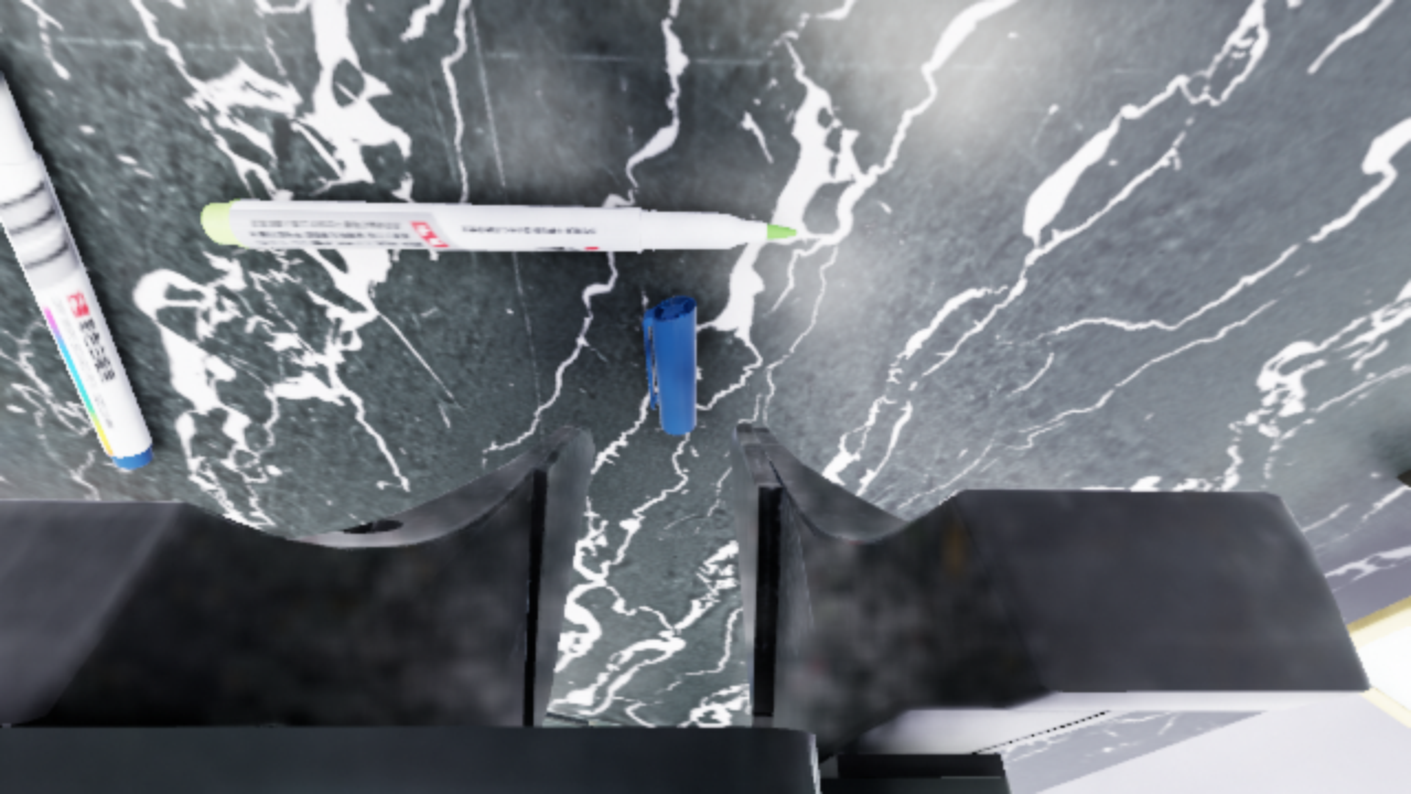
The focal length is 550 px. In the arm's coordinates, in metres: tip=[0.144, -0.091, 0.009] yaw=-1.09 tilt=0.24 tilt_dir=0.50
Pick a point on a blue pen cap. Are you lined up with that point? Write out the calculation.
Blue pen cap: at (682, 329)
Where the gripper would land: (669, 383)
Offset right in the picture ≈ 0.003 m
Offset up in the picture ≈ 0.017 m
Picture right, in the arm's axes = (cos(yaw), sin(yaw)) = (cos(-1.09), sin(-1.09)) = (0.462, -0.887)
Picture up, in the arm's axes = (-sin(yaw), cos(yaw)) = (0.887, 0.462)
Move = offset right * picture right + offset up * picture up = 0.003 * (0.462, -0.887) + 0.017 * (0.887, 0.462) = (0.016, 0.005) m
Target = tip + move = (0.144, -0.091) + (0.016, 0.005) = (0.160, -0.086) m
Distance to move = sqrt(0.016^2 + 0.005^2) = 0.017 m
Lined up (within 0.02 m)? 0.017 < 0.02, so yes
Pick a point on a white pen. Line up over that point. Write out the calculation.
White pen: at (415, 228)
Where the gripper would land: (669, 383)
Offset right in the picture ≈ -0.057 m
Offset up in the picture ≈ 0.043 m
Picture right, in the arm's axes = (cos(yaw), sin(yaw)) = (cos(-1.09), sin(-1.09)) = (0.462, -0.887)
Picture up, in the arm's axes = (-sin(yaw), cos(yaw)) = (0.887, 0.462)
Move = offset right * picture right + offset up * picture up = -0.057 * (0.462, -0.887) + 0.043 * (0.887, 0.462) = (0.012, 0.070) m
Target = tip + move = (0.144, -0.091) + (0.012, 0.070) = (0.156, -0.021) m
Distance to move = sqrt(0.012^2 + 0.070^2) = 0.071 m
Lined up before the move (within 0.02 m)? 0.071 >= 0.02, so no
